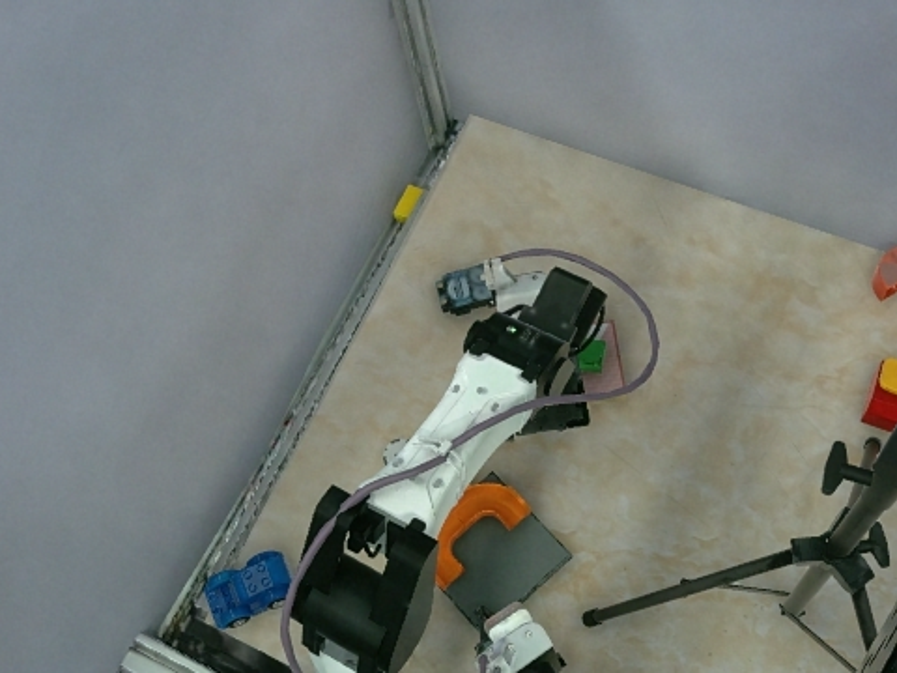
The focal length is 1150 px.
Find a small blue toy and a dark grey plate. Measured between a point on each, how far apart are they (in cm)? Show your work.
Small blue toy: at (228, 593), depth ~ 124.1 cm
Dark grey plate: at (490, 550), depth ~ 122.7 cm
Gap in the image plane ~ 28.6 cm
Depth gap = 124.1 - 122.7 = 1.4 cm
Straight-line distance = sqrt(gap in the image plane**2 + depth gap**2) = sqrt(28.6**2 + 1.4**2) = 28.6 cm
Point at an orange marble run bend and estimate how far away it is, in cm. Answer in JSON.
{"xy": [509, 503], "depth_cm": 124.0}
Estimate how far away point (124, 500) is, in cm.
113.1
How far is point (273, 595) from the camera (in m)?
1.223
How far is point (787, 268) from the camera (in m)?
1.328
